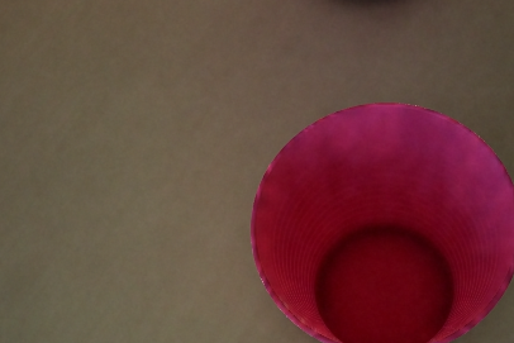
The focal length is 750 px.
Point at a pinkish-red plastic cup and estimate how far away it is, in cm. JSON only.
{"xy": [431, 239], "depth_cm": 28.8}
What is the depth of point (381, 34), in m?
0.33
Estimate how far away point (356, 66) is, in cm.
32.5
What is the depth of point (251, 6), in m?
0.34
